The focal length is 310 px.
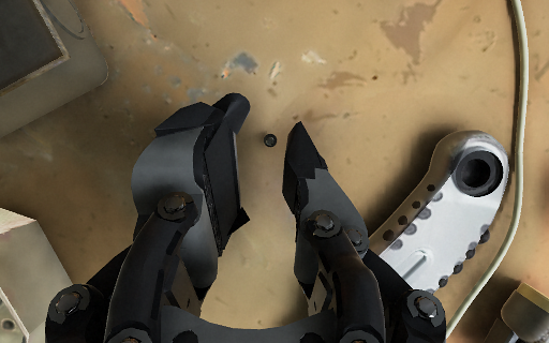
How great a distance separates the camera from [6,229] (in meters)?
0.14

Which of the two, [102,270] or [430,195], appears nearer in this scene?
[102,270]

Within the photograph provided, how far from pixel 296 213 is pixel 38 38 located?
0.350 ft

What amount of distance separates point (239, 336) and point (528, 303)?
0.16m

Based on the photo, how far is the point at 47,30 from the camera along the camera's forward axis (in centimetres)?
10.4

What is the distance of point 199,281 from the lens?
0.339 ft

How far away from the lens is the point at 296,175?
10.6 cm

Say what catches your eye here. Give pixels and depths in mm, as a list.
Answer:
- white wire (518, 199): 153 mm

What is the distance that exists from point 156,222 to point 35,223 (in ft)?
0.42

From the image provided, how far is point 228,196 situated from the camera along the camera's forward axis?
0.12 metres

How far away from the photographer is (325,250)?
78 millimetres

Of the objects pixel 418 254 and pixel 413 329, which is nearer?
pixel 413 329

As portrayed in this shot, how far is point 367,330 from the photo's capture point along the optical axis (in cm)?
6.1

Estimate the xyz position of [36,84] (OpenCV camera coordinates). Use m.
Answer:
(-0.090, -0.033, 0.117)

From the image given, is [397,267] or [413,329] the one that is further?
[397,267]

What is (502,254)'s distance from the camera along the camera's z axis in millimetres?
153

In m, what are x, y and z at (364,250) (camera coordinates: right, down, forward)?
(0.025, 0.022, 0.088)
